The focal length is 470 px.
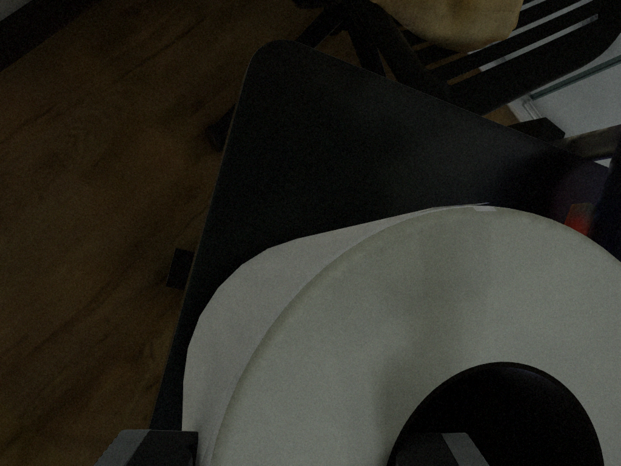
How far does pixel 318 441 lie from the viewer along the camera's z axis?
0.246 ft

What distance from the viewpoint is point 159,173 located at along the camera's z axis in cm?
89.5

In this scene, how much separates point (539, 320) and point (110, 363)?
89.3 cm

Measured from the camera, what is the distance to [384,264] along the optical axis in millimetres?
80

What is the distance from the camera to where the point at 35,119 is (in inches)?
32.86

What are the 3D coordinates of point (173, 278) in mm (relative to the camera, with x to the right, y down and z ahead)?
(-241, 80, 817)

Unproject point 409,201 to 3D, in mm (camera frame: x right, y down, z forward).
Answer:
(46, -15, 215)

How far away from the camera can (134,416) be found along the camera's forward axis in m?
0.857

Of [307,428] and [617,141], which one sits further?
[617,141]

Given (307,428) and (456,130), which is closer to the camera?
(307,428)

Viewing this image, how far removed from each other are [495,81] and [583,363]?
0.539 meters

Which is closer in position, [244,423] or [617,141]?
[244,423]

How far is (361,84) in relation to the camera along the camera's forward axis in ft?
0.693

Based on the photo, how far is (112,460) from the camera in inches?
2.85

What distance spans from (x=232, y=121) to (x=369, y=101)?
0.206 feet

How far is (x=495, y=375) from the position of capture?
0.365 ft

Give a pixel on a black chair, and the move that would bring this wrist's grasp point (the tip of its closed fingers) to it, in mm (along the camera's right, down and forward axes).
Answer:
[508,85], offset (244, -223, 477)

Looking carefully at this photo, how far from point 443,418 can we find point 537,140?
162 millimetres
